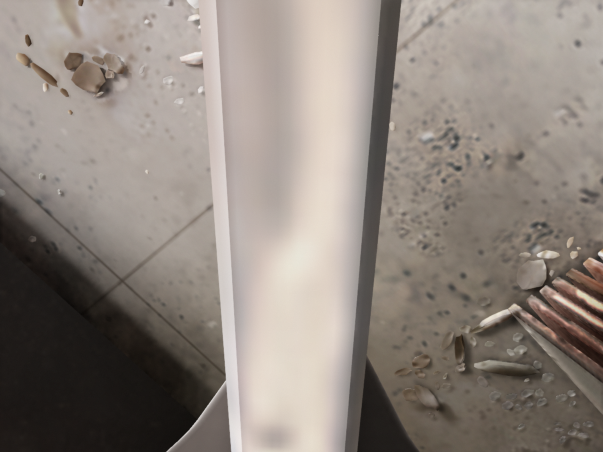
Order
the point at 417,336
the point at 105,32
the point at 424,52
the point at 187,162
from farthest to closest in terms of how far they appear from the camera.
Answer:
the point at 417,336
the point at 187,162
the point at 105,32
the point at 424,52

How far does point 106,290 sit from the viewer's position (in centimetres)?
50.2

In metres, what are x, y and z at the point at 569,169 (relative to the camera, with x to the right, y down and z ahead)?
(0.163, -0.034, 0.399)

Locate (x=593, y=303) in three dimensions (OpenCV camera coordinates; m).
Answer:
(0.172, 0.046, 0.388)

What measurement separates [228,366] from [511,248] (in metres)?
0.424

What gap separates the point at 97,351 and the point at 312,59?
46.9 centimetres

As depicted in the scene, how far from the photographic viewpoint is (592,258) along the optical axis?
1.390ft

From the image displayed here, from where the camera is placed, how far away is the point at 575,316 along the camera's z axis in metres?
0.395

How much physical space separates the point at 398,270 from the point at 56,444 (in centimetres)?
24.3

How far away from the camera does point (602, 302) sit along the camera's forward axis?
38.3 cm

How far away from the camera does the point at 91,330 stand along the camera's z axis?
18.30 inches

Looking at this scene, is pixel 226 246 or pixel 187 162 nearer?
pixel 226 246

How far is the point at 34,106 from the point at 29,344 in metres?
0.157

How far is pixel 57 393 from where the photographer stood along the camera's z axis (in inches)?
16.32

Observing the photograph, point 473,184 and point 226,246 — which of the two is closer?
point 226,246

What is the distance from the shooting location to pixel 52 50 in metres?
0.417

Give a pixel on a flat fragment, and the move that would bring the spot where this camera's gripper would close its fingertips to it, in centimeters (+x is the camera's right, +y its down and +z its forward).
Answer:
(90, 82), offset (-13.6, -11.3, 30.9)

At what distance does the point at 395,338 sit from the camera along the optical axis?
0.479 m
